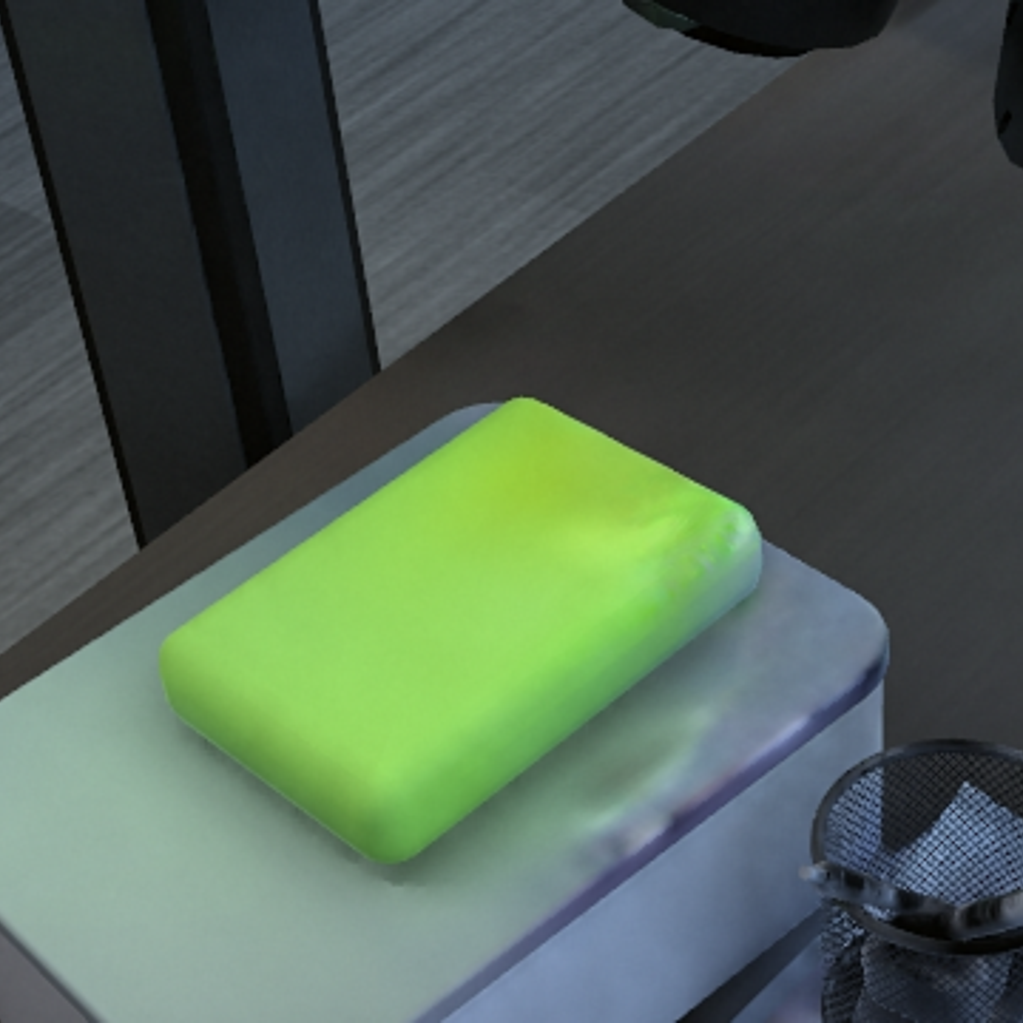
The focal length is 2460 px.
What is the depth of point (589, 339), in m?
1.19
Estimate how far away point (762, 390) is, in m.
1.14
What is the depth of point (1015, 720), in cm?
95.2
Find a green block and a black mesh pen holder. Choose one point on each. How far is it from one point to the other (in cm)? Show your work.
Green block: pixel (484, 535), depth ≈ 86.8 cm
Black mesh pen holder: pixel (905, 959), depth ≈ 79.2 cm
Gap across the image ≈ 18.6 cm
Depth gap = 86.8 - 79.2 = 7.6 cm
Total distance = √(gap across the image² + depth gap²) = √(18.6² + 7.6²) = 20.1 cm
